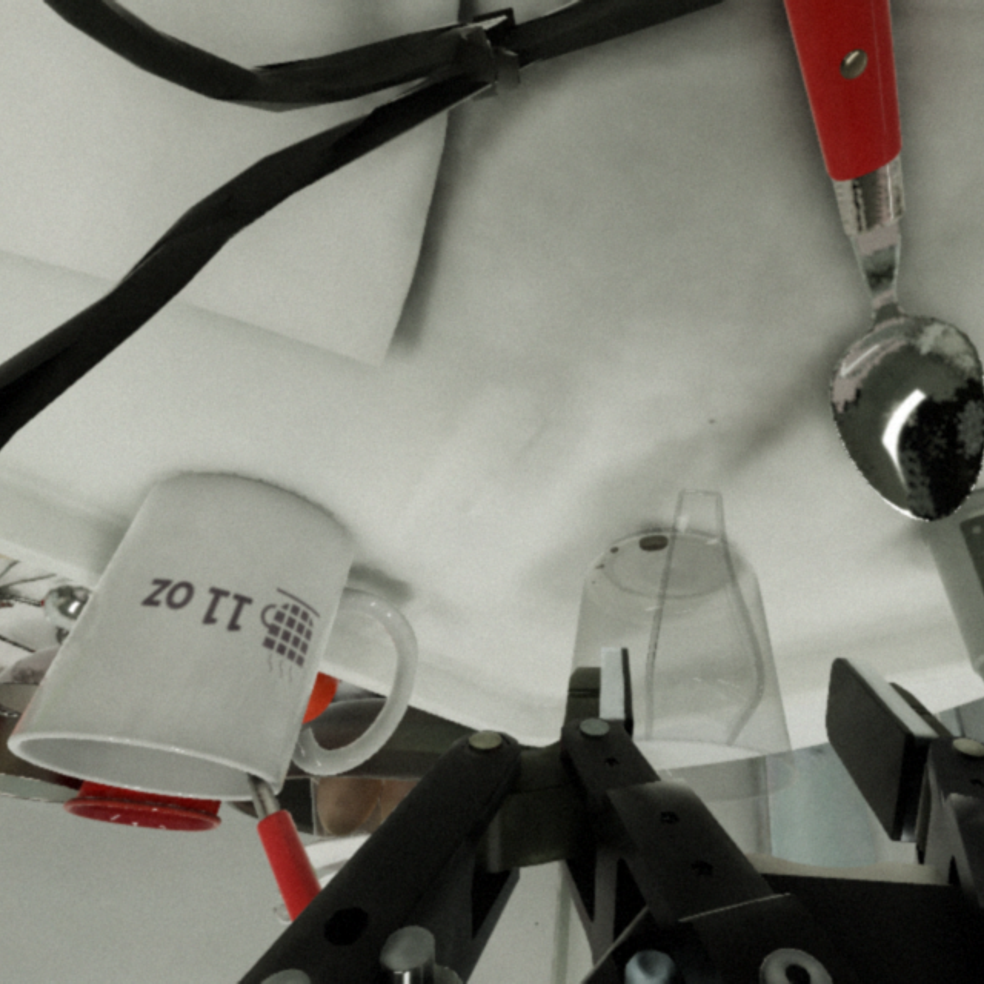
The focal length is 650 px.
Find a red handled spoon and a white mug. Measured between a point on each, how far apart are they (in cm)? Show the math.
Red handled spoon: at (929, 368), depth ≈ 17.5 cm
White mug: at (222, 681), depth ≈ 20.3 cm
Gap in the image plane ≈ 22.5 cm
Depth gap = 20.3 - 17.5 = 2.8 cm
Straight-line distance = sqrt(gap in the image plane^2 + depth gap^2) = sqrt(22.5^2 + 2.8^2) = 22.7 cm
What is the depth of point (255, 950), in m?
0.66
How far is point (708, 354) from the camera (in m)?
0.18
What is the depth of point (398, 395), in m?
0.20
